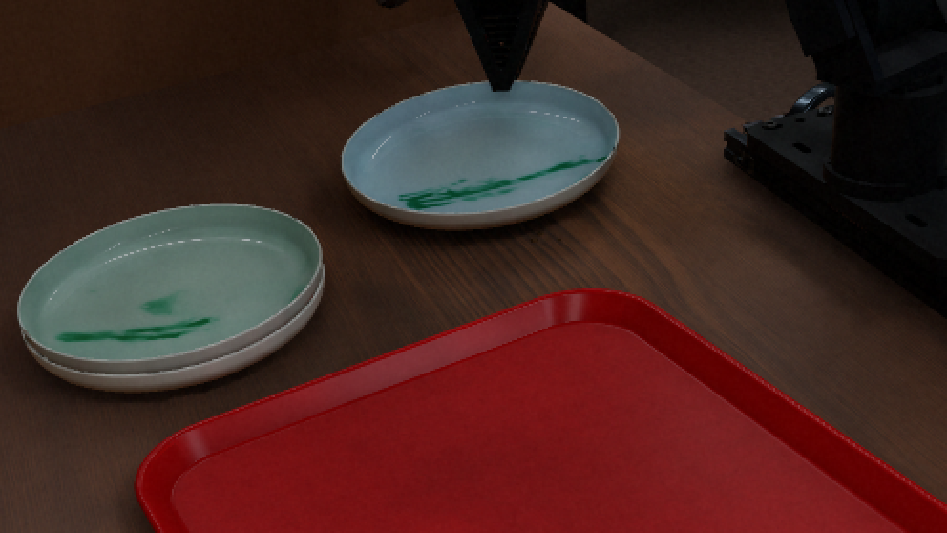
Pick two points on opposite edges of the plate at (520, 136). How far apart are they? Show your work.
True span ≈ 18.4 cm
Edge pixels: (340, 162), (616, 149)
Apparent span = √((616 - 340)² + (162 - 149)²) = 276 px
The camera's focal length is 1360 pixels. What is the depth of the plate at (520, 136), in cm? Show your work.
Depth = focal length × true span / apparent span = 1360 × 18.4 / 276 = 90.7 cm
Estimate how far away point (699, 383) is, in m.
0.700
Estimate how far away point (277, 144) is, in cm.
104.0
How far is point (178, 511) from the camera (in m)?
0.673
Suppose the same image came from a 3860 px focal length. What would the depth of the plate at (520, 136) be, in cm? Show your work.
Depth = focal length × true span / apparent span = 3860 × 18.4 / 276 = 257.3 cm
